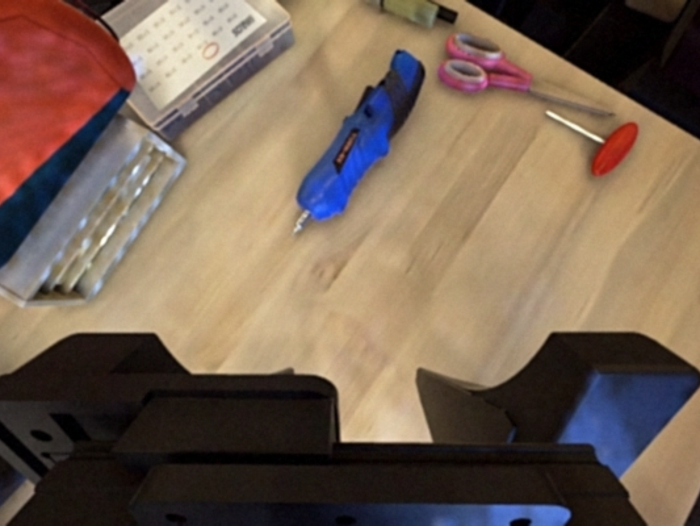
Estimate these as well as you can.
Prompt: Tell me the distance from the viewpoint to the red oval disc at (x=611, y=159). In mm, please.
Response: 267

Prompt: How far is the pink scissors at (x=462, y=53) located from the red oval disc at (x=611, y=159) in mm?
Response: 201

Prompt: Depth to the pink scissors at (x=462, y=53), please. In mm, please.
Response: 291

Prompt: Tell me the distance between the camera and the surface at (x=99, y=157). In mm, please.
Response: 232

Prompt: If you measured straight from the surface at (x=118, y=136) to the surface at (x=50, y=19) with a ruler, what would you get in mm?
Response: 77

Prompt: How far do you reckon the surface at (x=99, y=157) is from the surface at (x=262, y=258) in mm?
Response: 166

Prompt: Depth difference? the surface at (x=118, y=136) vs. the surface at (x=510, y=454). In mm, please.
Response: 197

Prompt: Which lies at the greater depth: the surface at (x=512, y=186) or the surface at (x=50, y=19)?
Response: surface at (x=512, y=186)

